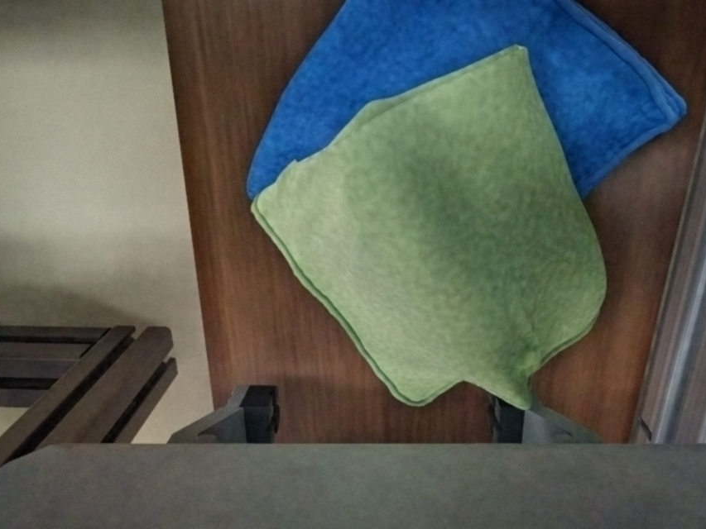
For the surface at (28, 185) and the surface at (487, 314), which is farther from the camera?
The surface at (28, 185)
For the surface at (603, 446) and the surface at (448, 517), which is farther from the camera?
The surface at (603, 446)
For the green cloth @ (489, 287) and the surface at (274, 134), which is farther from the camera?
The surface at (274, 134)
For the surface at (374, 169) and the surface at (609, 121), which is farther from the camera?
The surface at (609, 121)
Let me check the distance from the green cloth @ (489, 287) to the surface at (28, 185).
Around 304 mm
